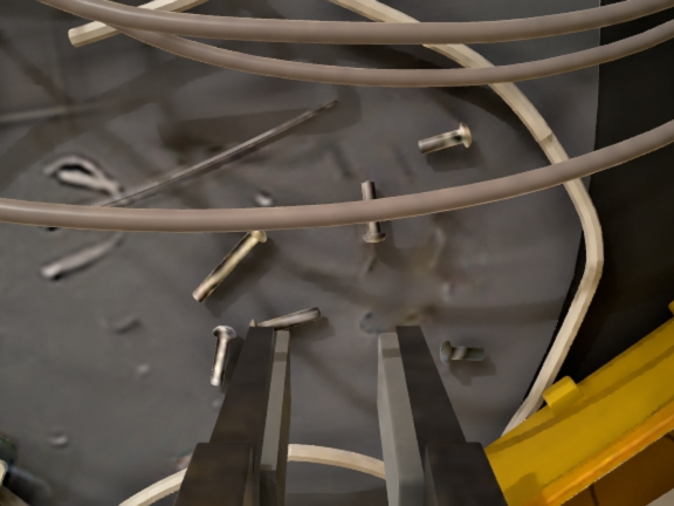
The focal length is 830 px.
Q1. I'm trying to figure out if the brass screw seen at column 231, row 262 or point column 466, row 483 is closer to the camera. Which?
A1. point column 466, row 483

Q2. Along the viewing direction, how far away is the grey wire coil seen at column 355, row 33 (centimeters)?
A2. 11.8

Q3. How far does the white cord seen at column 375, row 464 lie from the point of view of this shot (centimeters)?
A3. 19.6

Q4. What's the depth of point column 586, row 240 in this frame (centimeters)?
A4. 19.4

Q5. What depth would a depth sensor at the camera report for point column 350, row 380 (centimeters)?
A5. 20.6

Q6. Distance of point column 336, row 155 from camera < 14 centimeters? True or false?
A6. False

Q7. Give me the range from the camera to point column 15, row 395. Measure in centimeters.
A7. 21.0

